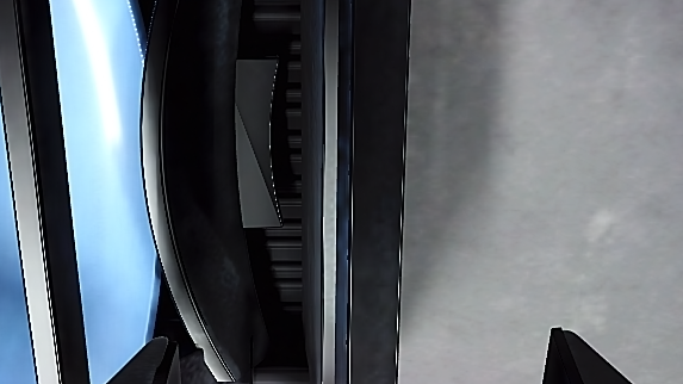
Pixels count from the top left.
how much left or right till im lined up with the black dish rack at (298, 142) left 1.0 centimeters
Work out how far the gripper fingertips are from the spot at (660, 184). 11.8 centimeters
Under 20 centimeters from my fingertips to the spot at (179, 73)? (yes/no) yes
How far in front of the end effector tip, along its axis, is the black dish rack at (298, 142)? 9.1 centimeters
